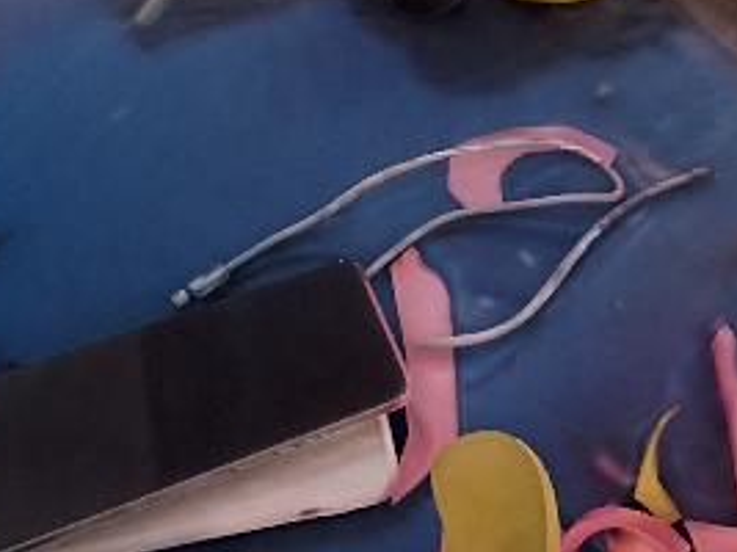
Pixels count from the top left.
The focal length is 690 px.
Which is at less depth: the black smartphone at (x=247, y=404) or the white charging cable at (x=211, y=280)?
The black smartphone
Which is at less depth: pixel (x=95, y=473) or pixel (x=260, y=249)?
Pixel (x=95, y=473)
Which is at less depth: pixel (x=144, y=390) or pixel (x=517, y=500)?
Pixel (x=517, y=500)
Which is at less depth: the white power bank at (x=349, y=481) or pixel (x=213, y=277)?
The white power bank at (x=349, y=481)
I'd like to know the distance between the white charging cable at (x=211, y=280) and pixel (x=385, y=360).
0.100 meters
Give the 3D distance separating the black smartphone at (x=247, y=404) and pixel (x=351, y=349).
0.044 meters
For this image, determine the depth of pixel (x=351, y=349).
0.274 meters
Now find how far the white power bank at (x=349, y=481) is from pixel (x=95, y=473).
0.089 meters
